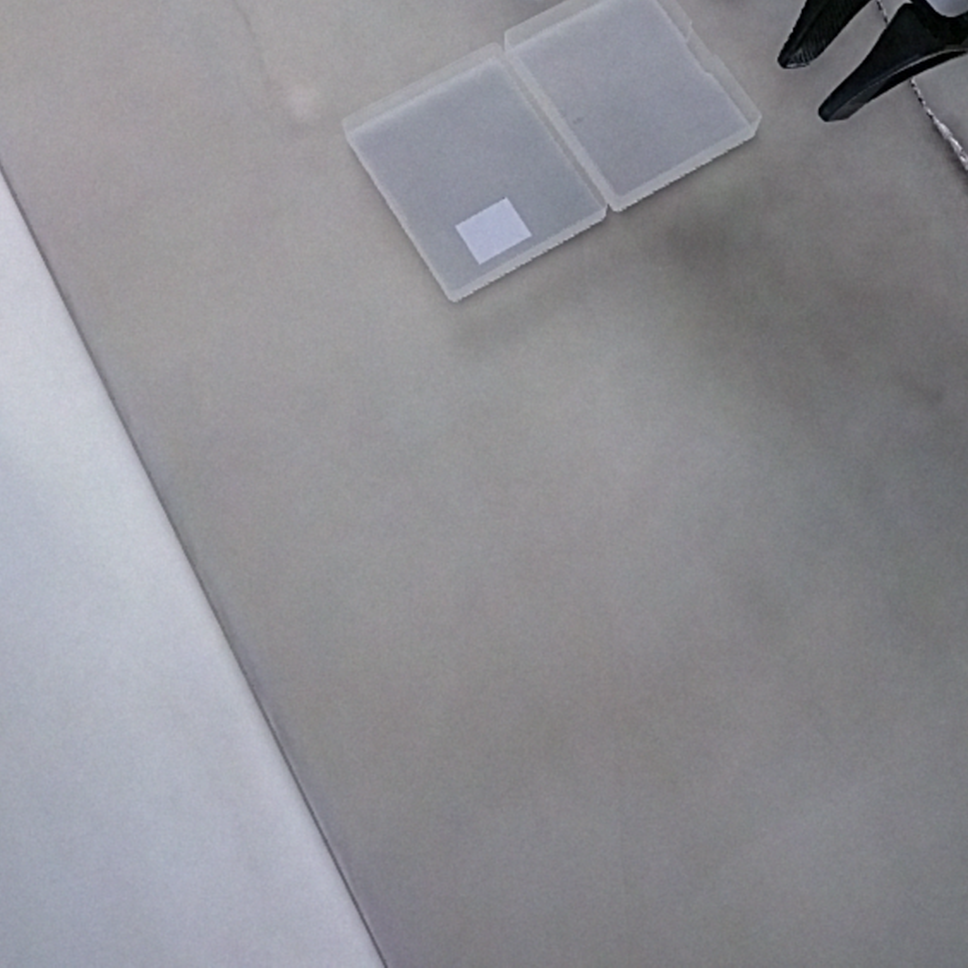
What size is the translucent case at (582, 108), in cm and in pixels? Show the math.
Physical span: about 18.4 cm
Opposite edges: (395, 212), (702, 42)
Span in pixels = sqrt((702 - 395)^2 + (212 - 42)^2) = 351 px
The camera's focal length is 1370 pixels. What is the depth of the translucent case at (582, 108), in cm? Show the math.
Depth = focal length * physical span / span in pixels = 1370 * 18.4 / 351 = 71.8 cm
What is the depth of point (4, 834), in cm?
20.1
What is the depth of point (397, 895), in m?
0.571
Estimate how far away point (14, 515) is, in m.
0.315
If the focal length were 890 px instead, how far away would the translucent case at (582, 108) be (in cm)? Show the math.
Depth = focal length * physical span / span in pixels = 890 * 18.4 / 351 = 46.7 cm
